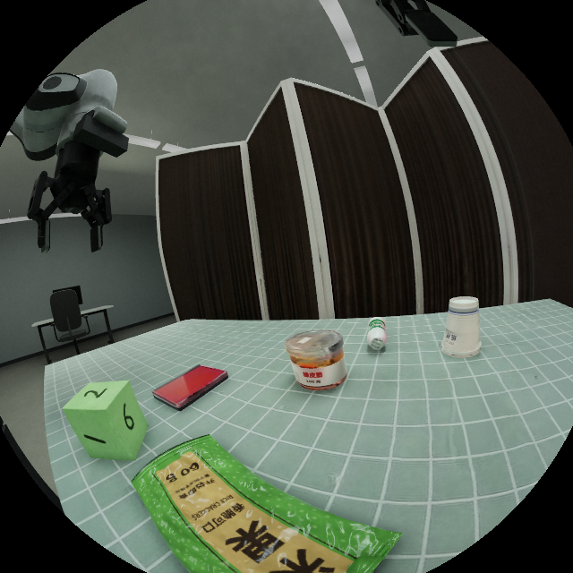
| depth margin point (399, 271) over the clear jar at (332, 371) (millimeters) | 654 |
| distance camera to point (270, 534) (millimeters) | 68 |
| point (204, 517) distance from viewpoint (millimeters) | 78 |
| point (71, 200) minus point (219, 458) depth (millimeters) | 33 |
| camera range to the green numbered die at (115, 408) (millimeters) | 154 |
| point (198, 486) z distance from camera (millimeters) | 105 |
